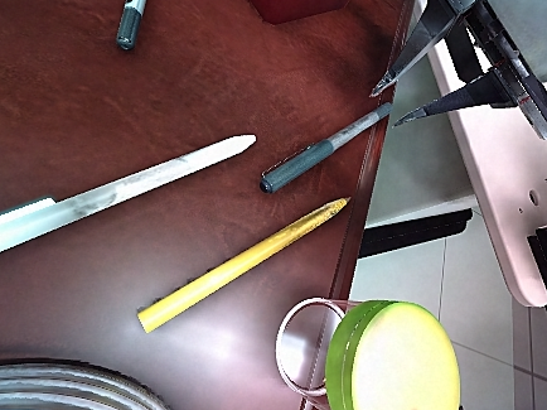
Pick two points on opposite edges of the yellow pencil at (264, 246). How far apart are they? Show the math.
Real span ≈ 12.4 cm
Edges: (142, 323), (343, 198)
Span in pixels = √((343 − 142)² + (323 − 198)²) = 237 px
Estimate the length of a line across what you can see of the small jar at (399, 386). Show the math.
Real span ≈ 5.0 cm
Edges: (326, 386), (459, 386)
Span in pixels = 459 − 326 = 133 px
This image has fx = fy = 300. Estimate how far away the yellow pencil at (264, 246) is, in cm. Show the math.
Distance = focal length × real span / span in pixels = 300 × 12.4 / 237 = 15.7 cm
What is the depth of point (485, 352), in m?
1.169
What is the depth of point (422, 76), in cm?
53.8
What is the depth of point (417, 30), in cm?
20.9
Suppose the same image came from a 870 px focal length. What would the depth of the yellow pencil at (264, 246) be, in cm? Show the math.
Distance = focal length × real span / span in pixels = 870 × 12.4 / 237 = 45.5 cm
